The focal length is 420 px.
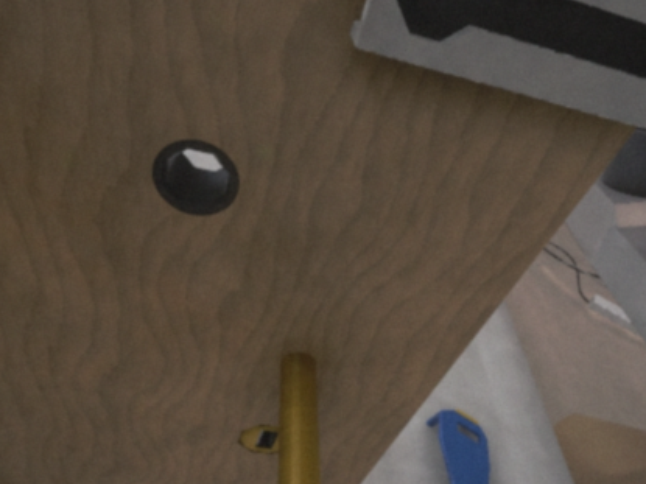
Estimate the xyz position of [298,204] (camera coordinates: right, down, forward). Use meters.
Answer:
(-0.006, -0.008, 0.088)

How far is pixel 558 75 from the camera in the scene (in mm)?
68

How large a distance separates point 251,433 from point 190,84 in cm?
11.5

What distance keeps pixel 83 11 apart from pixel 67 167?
0.029 meters

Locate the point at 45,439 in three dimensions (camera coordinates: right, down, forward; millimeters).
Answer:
(-95, 67, 138)

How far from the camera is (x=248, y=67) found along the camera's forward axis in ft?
0.232

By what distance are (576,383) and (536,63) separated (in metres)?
1.140

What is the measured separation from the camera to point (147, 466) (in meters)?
0.152

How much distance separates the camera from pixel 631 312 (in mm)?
356

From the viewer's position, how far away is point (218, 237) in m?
0.091

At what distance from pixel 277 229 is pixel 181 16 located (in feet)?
0.141

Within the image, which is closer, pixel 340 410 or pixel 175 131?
pixel 175 131

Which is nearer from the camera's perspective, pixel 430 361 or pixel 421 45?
pixel 421 45

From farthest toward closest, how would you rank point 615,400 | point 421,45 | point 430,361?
point 615,400 > point 430,361 > point 421,45

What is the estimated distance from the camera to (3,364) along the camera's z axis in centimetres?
11.3

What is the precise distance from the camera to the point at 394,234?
0.094 meters

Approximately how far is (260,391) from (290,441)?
0.032 m

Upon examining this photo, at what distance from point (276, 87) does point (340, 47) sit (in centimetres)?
1.2

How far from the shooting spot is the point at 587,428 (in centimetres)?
53.5

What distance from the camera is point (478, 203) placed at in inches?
3.55

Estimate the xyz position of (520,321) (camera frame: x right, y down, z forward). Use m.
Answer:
(0.505, 0.208, 1.131)

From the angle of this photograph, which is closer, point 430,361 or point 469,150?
point 469,150

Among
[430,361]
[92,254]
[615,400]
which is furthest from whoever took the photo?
[615,400]
